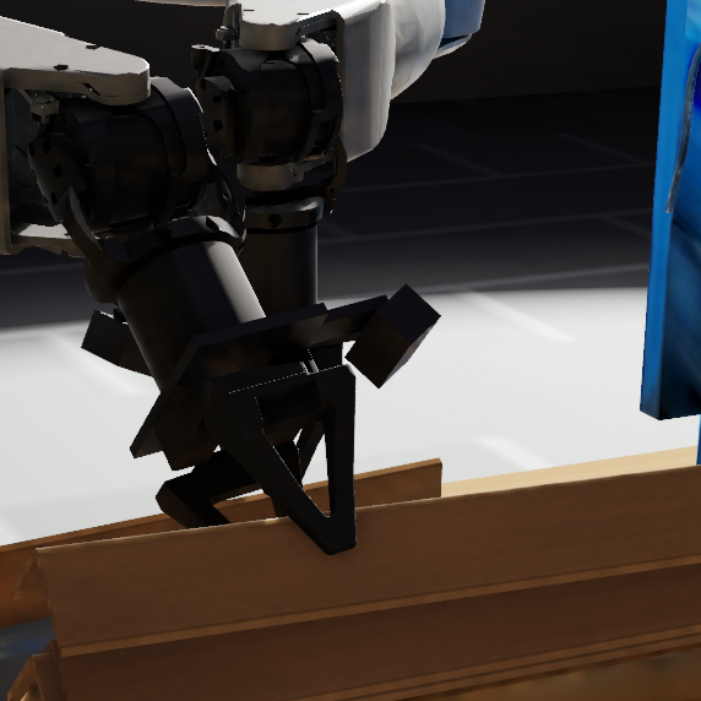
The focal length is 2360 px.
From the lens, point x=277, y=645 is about 99.3 centimetres away.
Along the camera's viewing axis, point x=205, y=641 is 98.2 centimetres out.
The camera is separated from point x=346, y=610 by 98.2 centimetres.
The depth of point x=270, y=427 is 100.1 centimetres.
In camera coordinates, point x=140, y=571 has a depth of 95.6 centimetres.
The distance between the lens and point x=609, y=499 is 105.5 centimetres.
